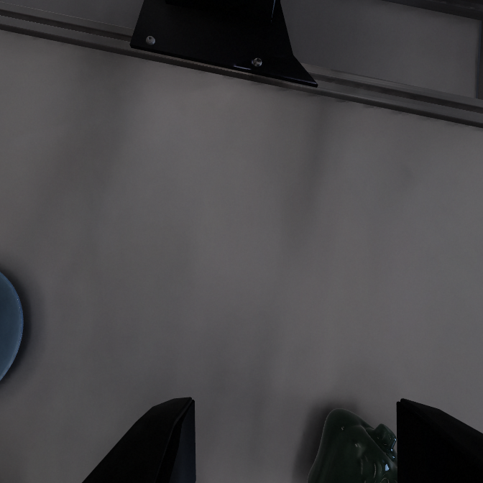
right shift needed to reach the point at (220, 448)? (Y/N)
N
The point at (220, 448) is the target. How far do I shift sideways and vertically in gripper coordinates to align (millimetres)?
The gripper should go 27 mm to the left and 70 mm down.
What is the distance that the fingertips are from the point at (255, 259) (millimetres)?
Roughly 106 mm.
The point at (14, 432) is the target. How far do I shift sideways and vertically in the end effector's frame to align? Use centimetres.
To center the point at (14, 432) on the tool axis, the gripper moves 15.6 cm to the left and 5.8 cm down.
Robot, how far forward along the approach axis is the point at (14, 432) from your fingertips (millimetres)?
It's 77 mm.
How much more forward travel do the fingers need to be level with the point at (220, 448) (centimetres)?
Approximately 7.9 cm.
